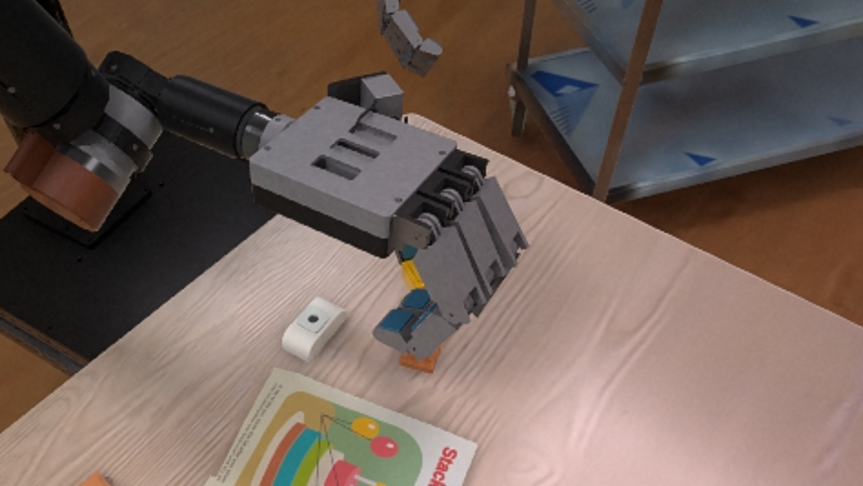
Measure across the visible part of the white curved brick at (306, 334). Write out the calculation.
Physical size: about 6.2 cm
Endpoints: (291, 352), (333, 304)
Size in the image = sqrt((333 - 291)^2 + (352 - 304)^2) = 64 px
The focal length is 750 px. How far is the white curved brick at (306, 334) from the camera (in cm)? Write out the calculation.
Depth = focal length * physical size / size in the image = 750 * 6.2 / 64 = 72.7 cm
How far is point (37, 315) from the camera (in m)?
1.25
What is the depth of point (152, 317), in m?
0.76
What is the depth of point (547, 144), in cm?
196.6
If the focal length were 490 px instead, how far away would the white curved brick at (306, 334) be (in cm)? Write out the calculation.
Depth = focal length * physical size / size in the image = 490 * 6.2 / 64 = 47.5 cm
